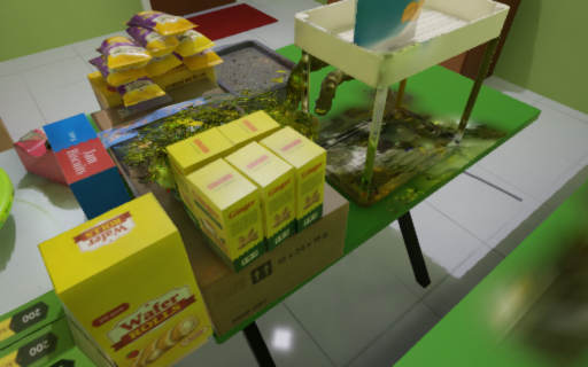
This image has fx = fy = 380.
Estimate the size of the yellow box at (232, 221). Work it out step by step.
Actual span ~ 13.1 cm
Opposite edges: (215, 160), (246, 267)
Apparent span = sqrt((246 - 215)**2 + (267 - 160)**2) = 111 px
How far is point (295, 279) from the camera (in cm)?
55.8
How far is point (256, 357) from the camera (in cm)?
103.9
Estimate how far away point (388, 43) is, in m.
0.597
